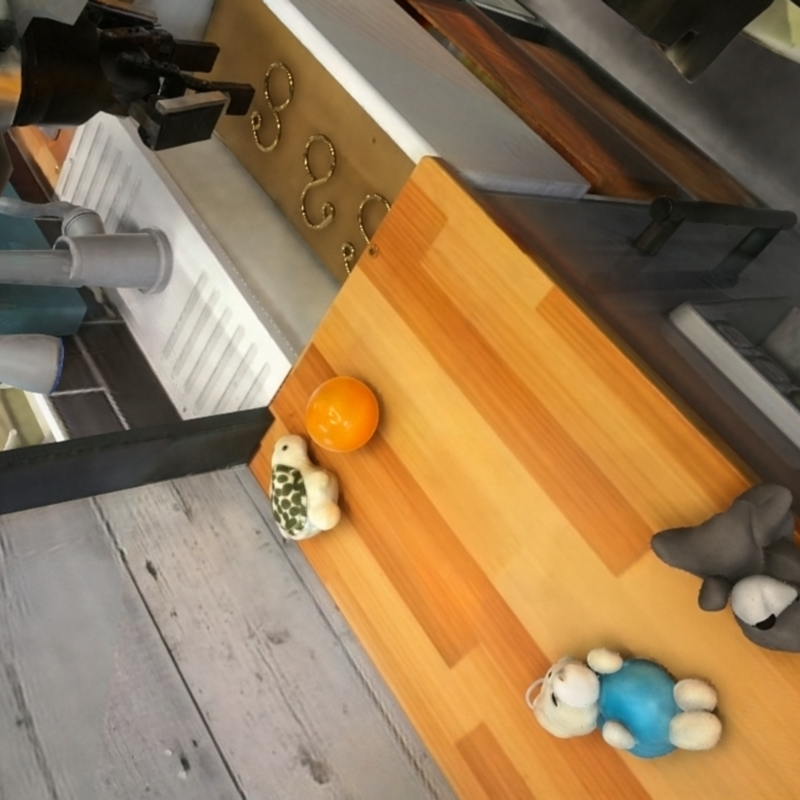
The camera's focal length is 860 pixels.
the orange ball real width: 41 mm
estimated depth of the gold hook at x=278, y=108: 668 mm
